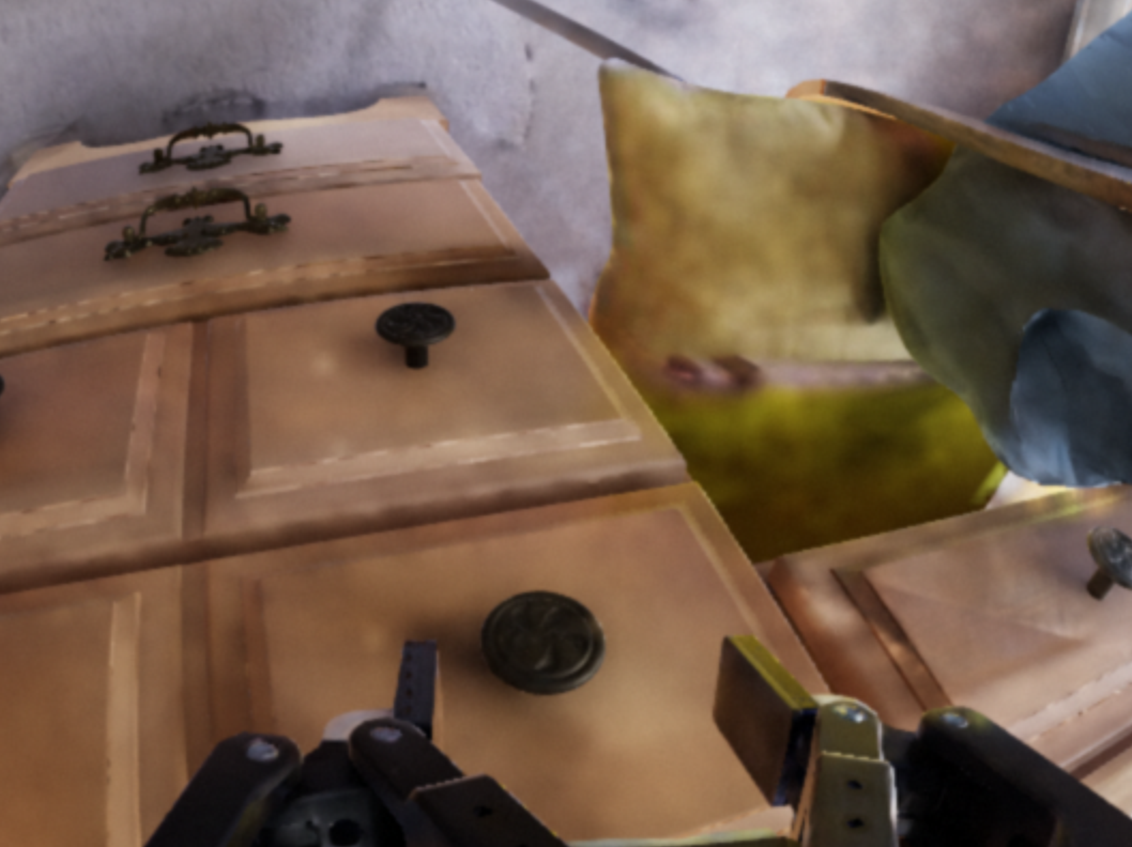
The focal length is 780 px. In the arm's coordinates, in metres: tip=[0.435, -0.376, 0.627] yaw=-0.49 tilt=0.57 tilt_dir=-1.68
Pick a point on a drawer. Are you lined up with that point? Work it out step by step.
Drawer: pixel (118, 264)
Spot straight below the gripper: (319, 65)
Gap right in the picture ~ -0.140 m
Gap up in the picture ~ -0.028 m
Picture right, in the arm's axes = (cos(yaw), sin(yaw)) = (cos(-0.49), sin(-0.49)) = (0.882, -0.471)
Picture up, in the arm's axes = (-sin(yaw), cos(yaw)) = (0.471, 0.882)
Move = gap right * picture right + gap up * picture up = -0.140 * (0.882, -0.471) + (-0.028) * (0.471, 0.882) = (-0.137, 0.041) m
Target = tip + move = (0.435, -0.376) + (-0.137, 0.041) = (0.298, -0.335) m
Length of the move = sqrt((-0.137)**2 + 0.041**2) = 0.143 m
Lined up (within 0.02 m)? 0.143 >= 0.02, so no
